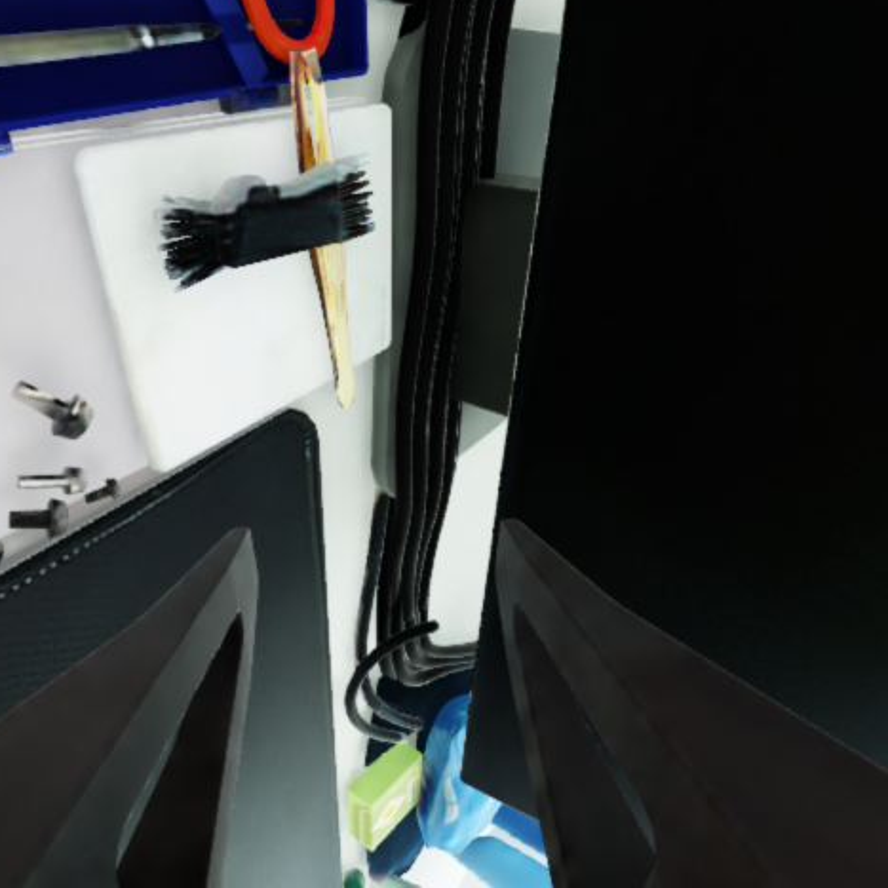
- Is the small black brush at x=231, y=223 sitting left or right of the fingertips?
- left
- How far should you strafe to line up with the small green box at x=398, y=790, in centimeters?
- right by 1.3 centimeters
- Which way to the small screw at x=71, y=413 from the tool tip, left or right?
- left
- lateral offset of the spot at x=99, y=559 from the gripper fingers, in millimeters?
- left by 59 millimeters
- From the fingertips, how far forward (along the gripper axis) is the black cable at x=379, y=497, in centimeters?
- 8.8 centimeters
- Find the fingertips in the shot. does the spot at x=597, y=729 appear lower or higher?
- lower
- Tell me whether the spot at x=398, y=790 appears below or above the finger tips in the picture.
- below
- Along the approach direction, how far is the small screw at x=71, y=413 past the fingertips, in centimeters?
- 0.8 centimeters
